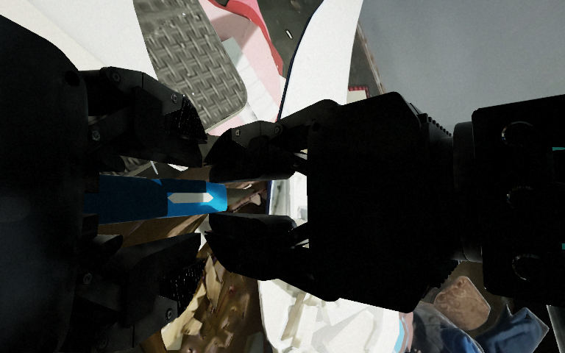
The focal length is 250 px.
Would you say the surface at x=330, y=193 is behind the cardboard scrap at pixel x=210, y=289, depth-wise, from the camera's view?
No
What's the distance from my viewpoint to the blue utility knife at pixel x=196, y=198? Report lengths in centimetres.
19.2 cm.
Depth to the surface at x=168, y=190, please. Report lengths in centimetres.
17.6 cm from the camera.
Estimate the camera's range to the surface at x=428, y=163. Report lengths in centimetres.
That's 8.4 cm.
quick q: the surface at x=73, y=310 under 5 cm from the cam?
No
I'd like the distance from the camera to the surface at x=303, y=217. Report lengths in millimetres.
Close to 408 mm.
